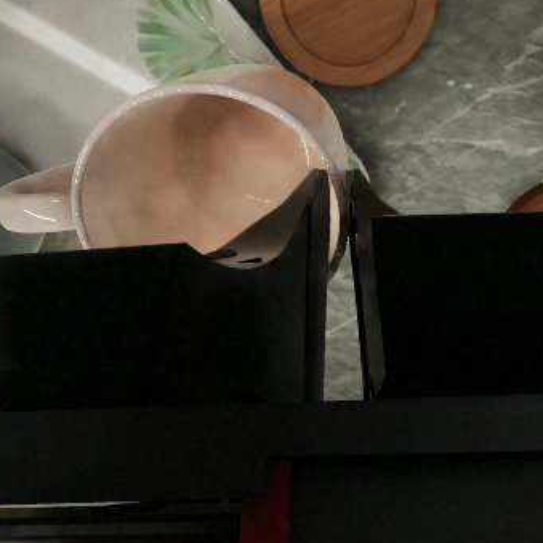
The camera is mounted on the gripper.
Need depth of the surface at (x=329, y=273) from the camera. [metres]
0.144 metres
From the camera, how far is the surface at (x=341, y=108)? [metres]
0.234 metres
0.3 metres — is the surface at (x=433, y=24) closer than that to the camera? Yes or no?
Yes
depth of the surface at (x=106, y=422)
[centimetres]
3.3 centimetres
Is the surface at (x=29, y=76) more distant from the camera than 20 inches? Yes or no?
No
